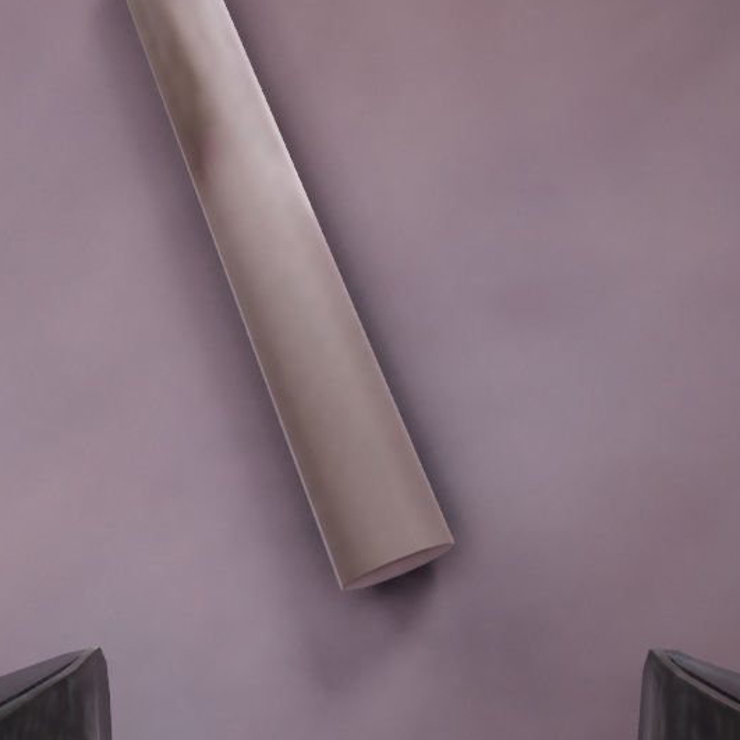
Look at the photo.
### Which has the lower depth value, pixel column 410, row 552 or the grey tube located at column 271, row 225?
Pixel column 410, row 552.

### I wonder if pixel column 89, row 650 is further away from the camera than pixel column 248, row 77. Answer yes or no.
No.

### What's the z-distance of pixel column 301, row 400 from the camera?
~17.9 cm.

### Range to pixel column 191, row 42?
~21.2 cm.

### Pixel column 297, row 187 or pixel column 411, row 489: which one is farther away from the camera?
Pixel column 297, row 187.

